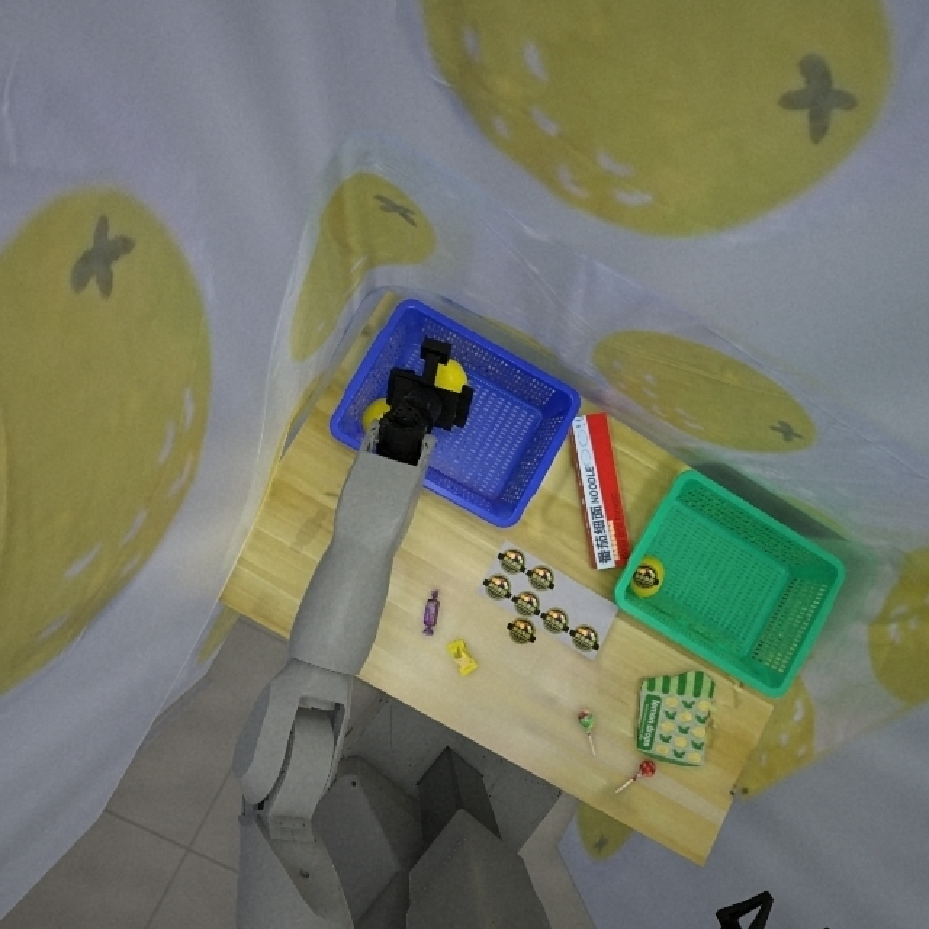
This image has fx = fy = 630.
From the image, the width of the label sheet located at (518, 587) is estimated at 4.1 inches.
The segment joining the green candy bag located at (671, 716) and the green plastic basket located at (706, 603) has a length of 8.4 inches.
Lengthwise, the label sheet located at (518, 587) comes in at around 9.5 inches.
